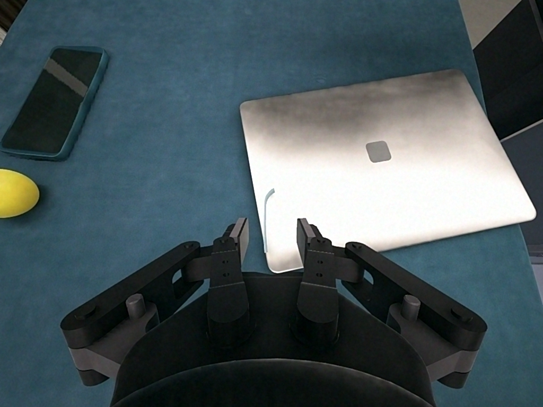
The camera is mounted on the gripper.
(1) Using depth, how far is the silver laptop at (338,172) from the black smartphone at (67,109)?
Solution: 35.0 centimeters.
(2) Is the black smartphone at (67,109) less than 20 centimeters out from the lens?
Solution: No.
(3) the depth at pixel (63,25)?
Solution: 30.0 centimeters.
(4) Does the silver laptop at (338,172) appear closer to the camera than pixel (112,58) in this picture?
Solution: Yes.
